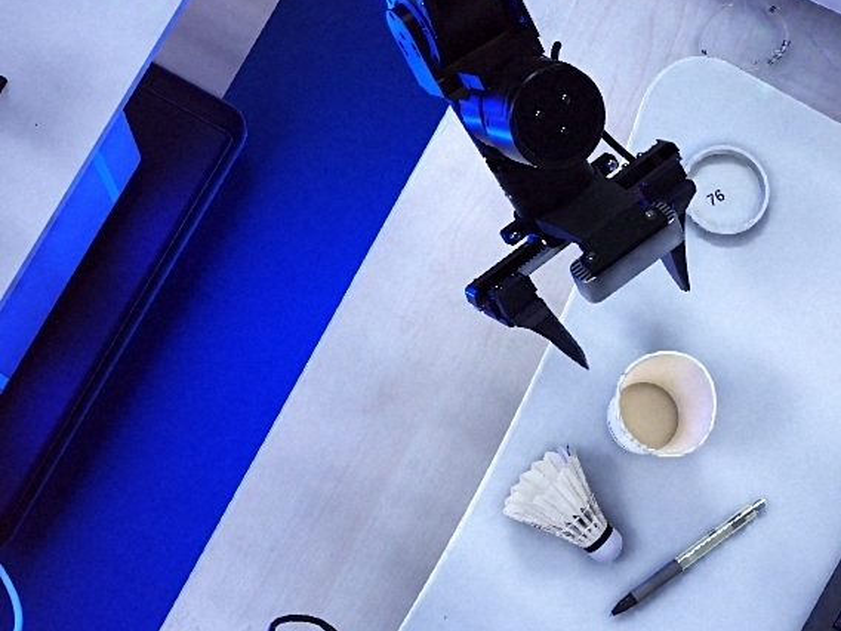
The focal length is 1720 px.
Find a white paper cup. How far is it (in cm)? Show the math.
Position in the image: (680, 421)
Endpoints: (610, 404), (716, 404)
Span in the image = 716 − 610 = 106 px
Real span ≈ 7.5 cm
Distance from the camera = focal length × real span ÷ span in the image = 1720 × 7.5 ÷ 106 = 121.7 cm
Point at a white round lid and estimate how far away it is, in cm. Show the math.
Position in the image: (718, 168)
Endpoints: (725, 145), (728, 233)
Span in the image = √((728 − 725)² + (233 − 145)²) = 88 px
Real span ≈ 6.7 cm
Distance from the camera = focal length × real span ÷ span in the image = 1720 × 6.7 ÷ 88 = 131.0 cm
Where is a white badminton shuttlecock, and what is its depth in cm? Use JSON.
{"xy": [557, 479], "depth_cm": 116.5}
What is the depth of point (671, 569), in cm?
121.5
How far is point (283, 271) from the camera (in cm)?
202.5
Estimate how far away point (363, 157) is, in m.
2.058
